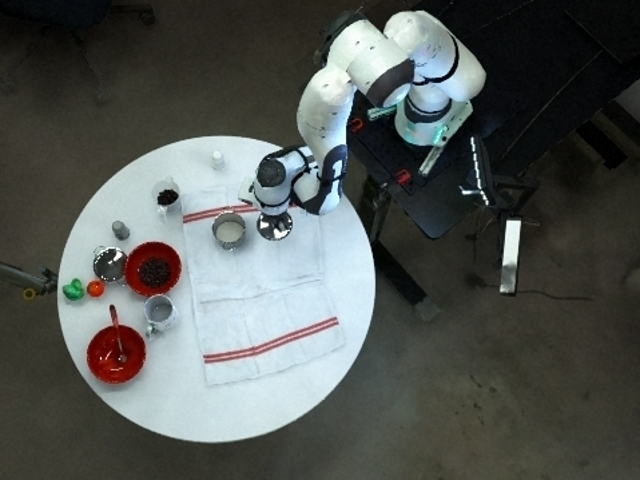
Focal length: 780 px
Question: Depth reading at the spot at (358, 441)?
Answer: Approx. 2.81 m.

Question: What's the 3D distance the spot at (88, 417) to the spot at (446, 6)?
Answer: Approx. 1.87 m.

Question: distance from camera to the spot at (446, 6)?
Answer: Approx. 2.37 m.

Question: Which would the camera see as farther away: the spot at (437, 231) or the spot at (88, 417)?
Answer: The spot at (88, 417).

